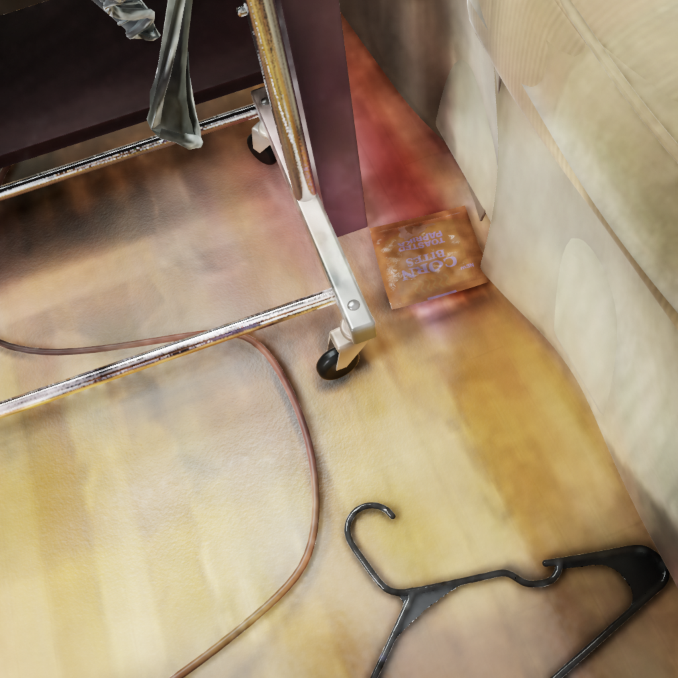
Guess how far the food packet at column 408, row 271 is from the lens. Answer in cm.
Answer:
82.8 centimeters
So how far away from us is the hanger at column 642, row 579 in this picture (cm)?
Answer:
66.1 centimeters
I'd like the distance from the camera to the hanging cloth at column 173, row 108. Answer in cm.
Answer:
38.5 centimeters
